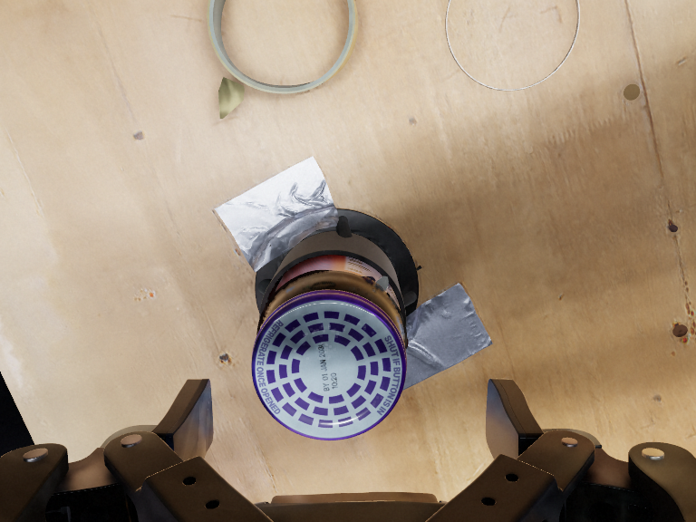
Q1. Depth of the black holder seen at 401,271 from the viewer (millimeters)? Digits only.
A1. 367

Q2. Where along the depth axis is the beige tape roll seen at 214,23, counting from the camera (millimeters)? Digits only.
A2. 320

Q3. What's the distance to pixel 445,191 from the camera position (millimeters)? Digits only.
A3. 362

